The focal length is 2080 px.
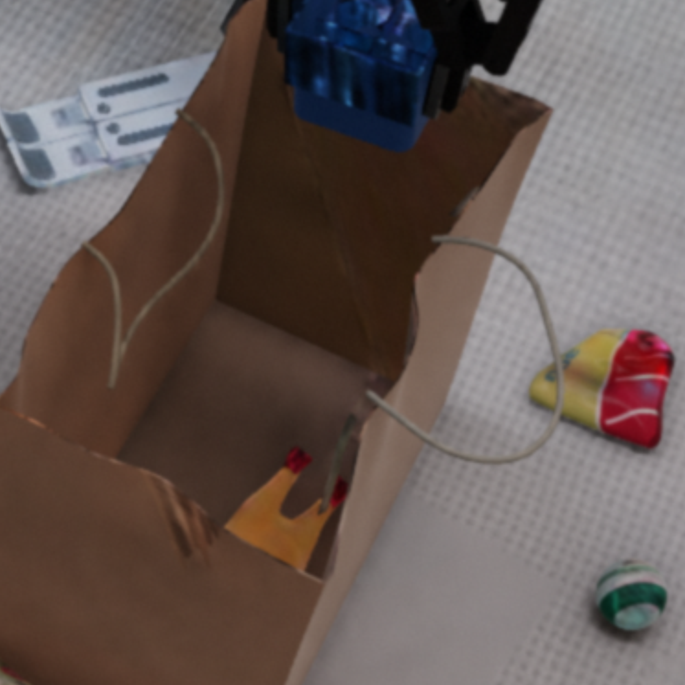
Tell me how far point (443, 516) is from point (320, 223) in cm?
17.9

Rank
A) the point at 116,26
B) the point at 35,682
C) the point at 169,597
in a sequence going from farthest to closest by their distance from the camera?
the point at 116,26 → the point at 35,682 → the point at 169,597

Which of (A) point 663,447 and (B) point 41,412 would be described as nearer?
(B) point 41,412

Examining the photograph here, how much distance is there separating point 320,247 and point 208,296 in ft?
0.303

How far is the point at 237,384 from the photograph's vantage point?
3.913ft

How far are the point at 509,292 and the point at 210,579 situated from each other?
42.1 centimetres

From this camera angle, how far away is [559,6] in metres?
1.385

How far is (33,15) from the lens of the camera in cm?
132.9

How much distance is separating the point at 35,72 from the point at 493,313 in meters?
0.326

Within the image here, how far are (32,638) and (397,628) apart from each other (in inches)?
8.38

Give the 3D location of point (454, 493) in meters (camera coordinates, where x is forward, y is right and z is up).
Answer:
(1.170, 0.063, -0.085)

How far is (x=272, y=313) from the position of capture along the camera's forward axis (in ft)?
3.965

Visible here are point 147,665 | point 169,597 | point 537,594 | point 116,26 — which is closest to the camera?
point 169,597

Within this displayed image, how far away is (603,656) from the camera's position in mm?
1125

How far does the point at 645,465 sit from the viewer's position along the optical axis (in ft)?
3.922

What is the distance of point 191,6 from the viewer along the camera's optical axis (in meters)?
1.349

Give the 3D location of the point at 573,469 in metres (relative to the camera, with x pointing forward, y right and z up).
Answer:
(1.188, 0.132, -0.072)

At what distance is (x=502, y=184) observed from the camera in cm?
99.9

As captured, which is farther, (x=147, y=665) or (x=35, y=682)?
(x=35, y=682)

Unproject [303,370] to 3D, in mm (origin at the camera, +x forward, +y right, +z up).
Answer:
(1204, -22, -16)

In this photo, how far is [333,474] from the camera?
890 millimetres

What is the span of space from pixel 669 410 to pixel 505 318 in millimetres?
110

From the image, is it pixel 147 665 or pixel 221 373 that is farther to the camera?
pixel 221 373
